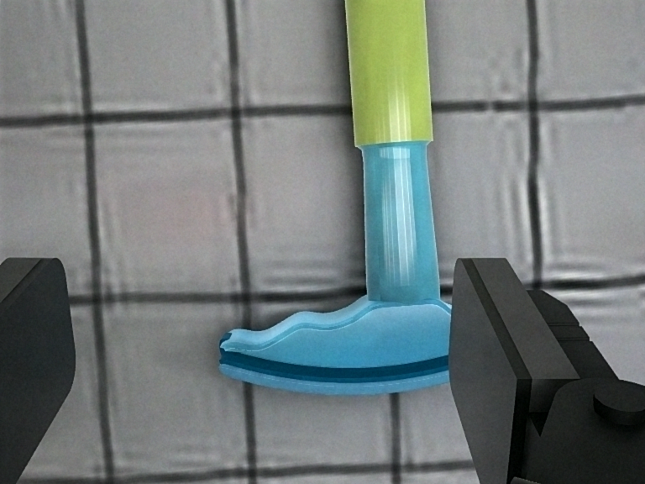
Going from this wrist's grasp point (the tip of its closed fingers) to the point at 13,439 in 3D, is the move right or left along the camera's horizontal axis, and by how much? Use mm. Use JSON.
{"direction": "left", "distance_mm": 30}

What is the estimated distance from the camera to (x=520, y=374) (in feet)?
0.267

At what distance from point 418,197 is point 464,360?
82 millimetres

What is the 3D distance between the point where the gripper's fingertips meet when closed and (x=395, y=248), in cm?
7.4

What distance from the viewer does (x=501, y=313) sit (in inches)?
3.74

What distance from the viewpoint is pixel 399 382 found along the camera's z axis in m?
0.186

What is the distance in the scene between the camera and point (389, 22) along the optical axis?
0.591 feet

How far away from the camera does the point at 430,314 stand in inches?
7.33

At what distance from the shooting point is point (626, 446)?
6.8 cm

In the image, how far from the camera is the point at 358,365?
18.6cm

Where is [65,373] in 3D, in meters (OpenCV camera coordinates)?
(-0.039, 0.020, 0.117)

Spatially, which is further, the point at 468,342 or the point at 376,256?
the point at 376,256

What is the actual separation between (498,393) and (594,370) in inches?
0.46

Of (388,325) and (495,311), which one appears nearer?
(495,311)

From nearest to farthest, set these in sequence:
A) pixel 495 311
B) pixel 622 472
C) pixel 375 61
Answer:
pixel 622 472
pixel 495 311
pixel 375 61

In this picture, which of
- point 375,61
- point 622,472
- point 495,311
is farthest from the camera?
point 375,61

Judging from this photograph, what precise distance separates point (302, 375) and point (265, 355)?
0.033 feet

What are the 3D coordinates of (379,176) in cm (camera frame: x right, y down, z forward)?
(1.4, -1.6, 18.6)

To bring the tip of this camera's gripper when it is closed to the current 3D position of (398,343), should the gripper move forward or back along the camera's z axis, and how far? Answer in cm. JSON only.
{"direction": "forward", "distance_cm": 6.9}

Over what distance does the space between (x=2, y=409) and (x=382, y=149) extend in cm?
11.3

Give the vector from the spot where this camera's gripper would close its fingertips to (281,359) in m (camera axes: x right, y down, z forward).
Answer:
(0.000, 0.016, 0.068)

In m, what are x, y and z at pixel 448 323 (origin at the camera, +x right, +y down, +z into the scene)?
(0.030, 0.020, 0.186)

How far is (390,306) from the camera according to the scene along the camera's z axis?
0.610 feet

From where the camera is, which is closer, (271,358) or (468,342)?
(468,342)

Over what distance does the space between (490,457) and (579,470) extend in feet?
0.096

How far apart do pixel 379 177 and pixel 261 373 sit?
5.5cm

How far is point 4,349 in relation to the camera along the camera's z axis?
0.313 feet
